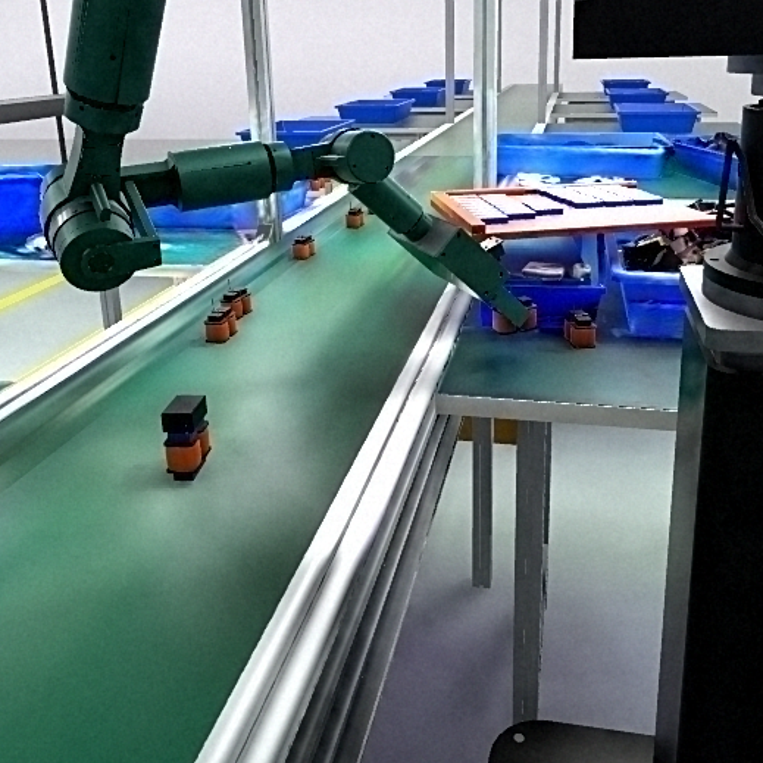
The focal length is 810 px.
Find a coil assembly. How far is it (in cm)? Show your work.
Pixel: (185, 431)
Opposite edges: (182, 395), (191, 480)
Span in pixels = sqrt((191 - 182)^2 + (480 - 395)^2) = 85 px
Real span: about 8.0 cm
Distance from the camera = focal length * real span / span in pixels = 810 * 8.0 / 85 = 76.2 cm
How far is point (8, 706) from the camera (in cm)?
50.5
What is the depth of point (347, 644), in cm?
58.1
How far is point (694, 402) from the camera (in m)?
0.558
